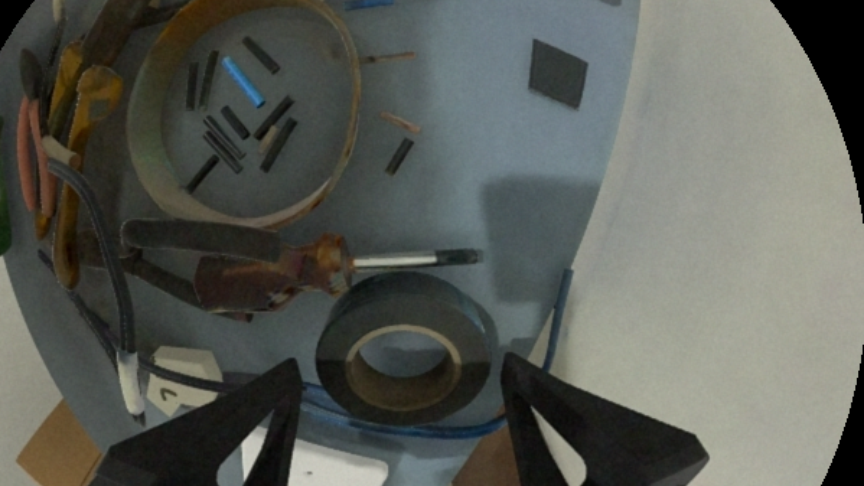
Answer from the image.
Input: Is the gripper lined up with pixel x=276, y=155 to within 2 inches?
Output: no
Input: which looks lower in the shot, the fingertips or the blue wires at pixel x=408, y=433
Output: the blue wires at pixel x=408, y=433
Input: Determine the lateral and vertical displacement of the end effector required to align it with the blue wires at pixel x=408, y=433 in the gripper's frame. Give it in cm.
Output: right: 0.4 centimeters and down: 5.5 centimeters
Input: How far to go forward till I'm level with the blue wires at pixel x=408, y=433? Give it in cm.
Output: 1.2 centimeters
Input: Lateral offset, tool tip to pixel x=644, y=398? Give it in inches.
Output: right: 10.0 inches
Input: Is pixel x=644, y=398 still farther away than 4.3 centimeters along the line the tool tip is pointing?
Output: yes
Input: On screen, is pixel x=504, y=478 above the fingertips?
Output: no
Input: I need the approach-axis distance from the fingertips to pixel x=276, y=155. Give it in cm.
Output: 1.4 centimeters
